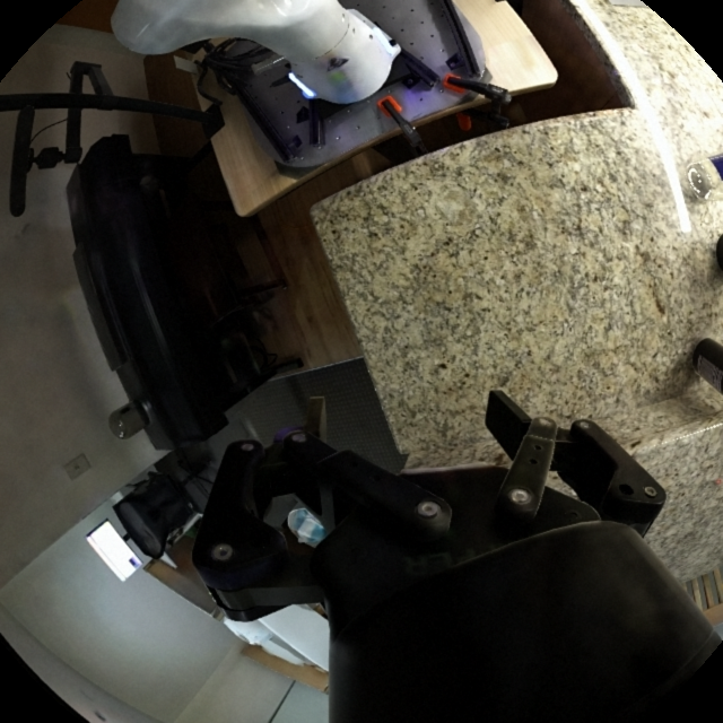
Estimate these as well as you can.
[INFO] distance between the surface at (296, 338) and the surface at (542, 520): 162cm
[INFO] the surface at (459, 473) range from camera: 9cm
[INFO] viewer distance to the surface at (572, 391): 43cm
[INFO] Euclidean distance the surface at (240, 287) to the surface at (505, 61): 163cm
